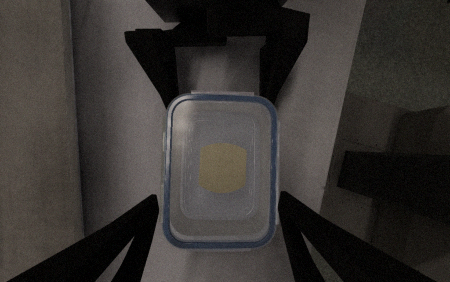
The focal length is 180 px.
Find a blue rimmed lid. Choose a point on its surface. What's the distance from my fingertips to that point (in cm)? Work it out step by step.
Where the fingertips would meet: at (218, 200), depth ≈ 11.1 cm
Blue rimmed lid: at (201, 126), depth ≈ 14.0 cm
Forward = object depth - fingertip depth = 14.0 - 11.1 = 2.9 cm
Right of the fingertips ≈ -1.5 cm
Down from the fingertips ≈ -4.8 cm
Distance = sqrt(forward^2 + right^2 + down^2) = sqrt(2.9^2 + (-1.5)^2 + (-4.8)^2) = 5.8 cm
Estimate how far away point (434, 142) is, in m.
0.48
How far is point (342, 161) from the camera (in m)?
0.59
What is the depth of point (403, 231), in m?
0.50
